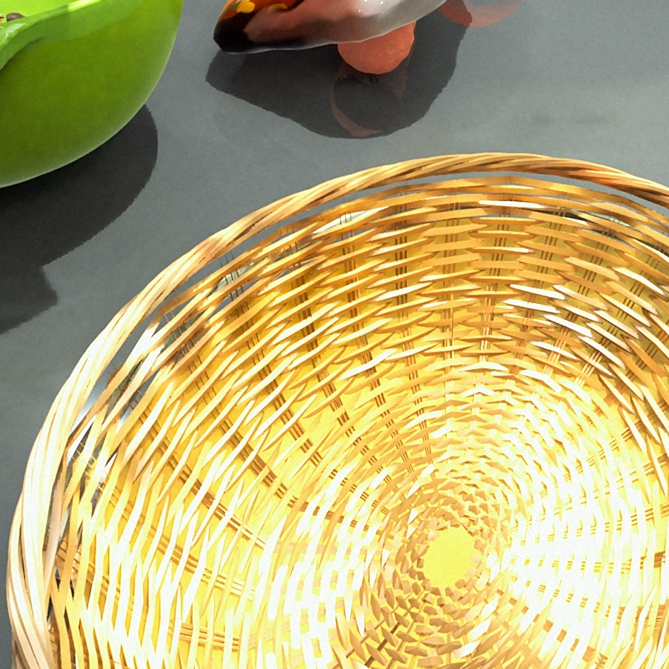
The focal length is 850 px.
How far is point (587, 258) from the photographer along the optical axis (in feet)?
0.904

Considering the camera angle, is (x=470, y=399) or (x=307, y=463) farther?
(x=470, y=399)

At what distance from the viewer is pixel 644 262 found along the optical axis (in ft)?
0.876

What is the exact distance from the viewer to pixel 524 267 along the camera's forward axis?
0.919 feet

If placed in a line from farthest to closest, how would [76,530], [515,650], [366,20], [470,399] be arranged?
[366,20]
[470,399]
[515,650]
[76,530]

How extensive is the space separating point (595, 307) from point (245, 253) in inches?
4.77

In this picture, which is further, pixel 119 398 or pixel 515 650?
pixel 515 650

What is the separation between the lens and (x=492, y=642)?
0.696 feet

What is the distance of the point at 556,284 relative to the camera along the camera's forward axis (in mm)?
280

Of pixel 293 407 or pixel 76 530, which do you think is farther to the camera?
pixel 293 407

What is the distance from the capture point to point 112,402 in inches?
7.89

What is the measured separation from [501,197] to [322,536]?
122mm

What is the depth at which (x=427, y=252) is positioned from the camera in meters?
0.271

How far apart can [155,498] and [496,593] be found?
3.69 inches

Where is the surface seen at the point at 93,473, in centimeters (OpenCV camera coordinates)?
(-5.0, 2.9, 17.7)

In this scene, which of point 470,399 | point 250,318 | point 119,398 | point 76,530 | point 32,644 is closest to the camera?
point 32,644

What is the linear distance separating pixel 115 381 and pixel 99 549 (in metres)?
0.036

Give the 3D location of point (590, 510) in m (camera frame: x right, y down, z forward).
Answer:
(0.075, 0.051, 0.245)

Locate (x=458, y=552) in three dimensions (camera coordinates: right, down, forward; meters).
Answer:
(0.034, 0.060, 0.232)

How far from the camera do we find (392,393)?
0.269m

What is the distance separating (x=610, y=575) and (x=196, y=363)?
12.6cm

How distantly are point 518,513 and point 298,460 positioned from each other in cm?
6.5

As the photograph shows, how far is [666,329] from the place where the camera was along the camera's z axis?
260mm
